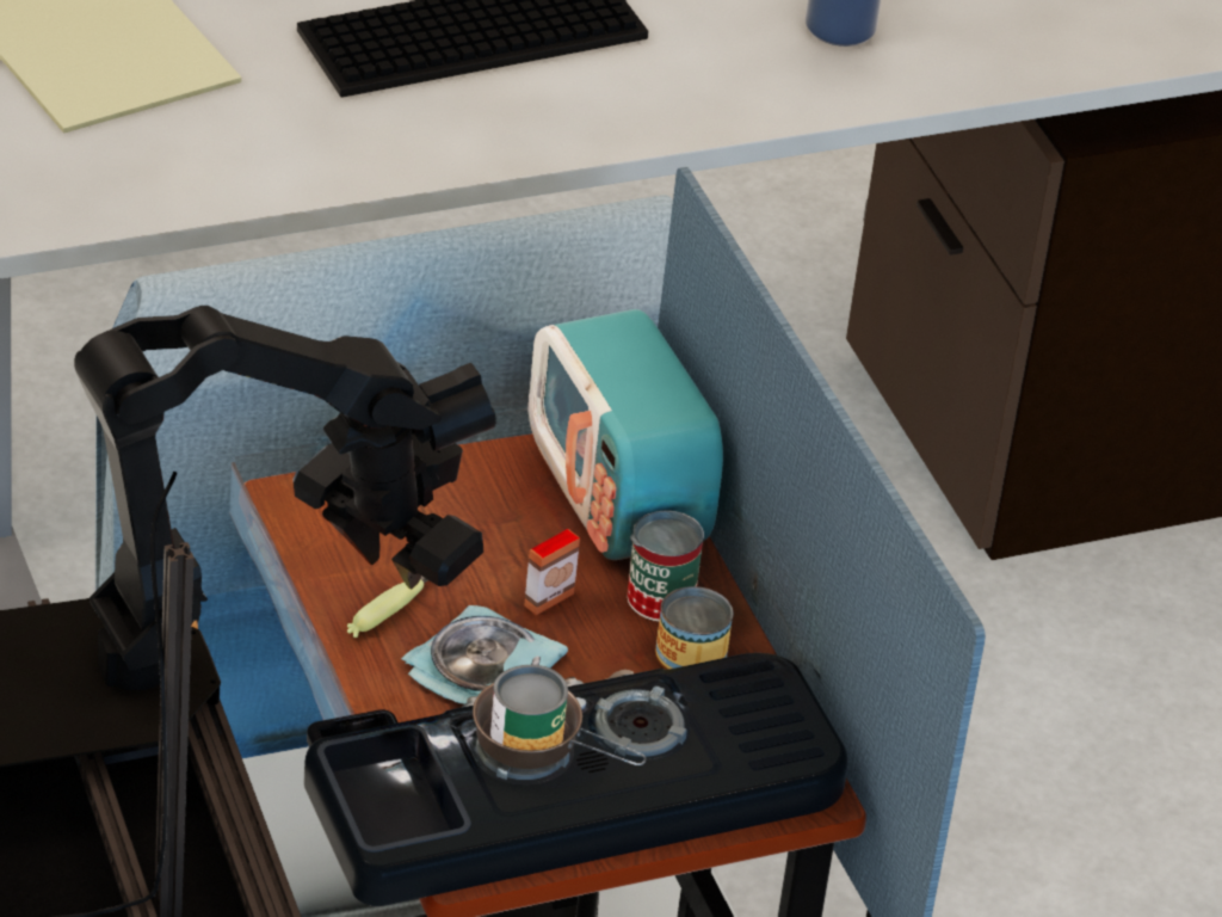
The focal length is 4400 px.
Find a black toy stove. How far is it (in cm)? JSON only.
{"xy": [723, 769], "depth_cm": 390.9}
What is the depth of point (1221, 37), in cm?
488.1
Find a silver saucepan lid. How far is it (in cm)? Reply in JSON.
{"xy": [480, 642], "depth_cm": 403.0}
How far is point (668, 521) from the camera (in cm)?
411.1
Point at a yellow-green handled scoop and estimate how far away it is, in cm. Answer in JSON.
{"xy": [366, 619], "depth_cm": 405.8}
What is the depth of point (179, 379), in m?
3.716
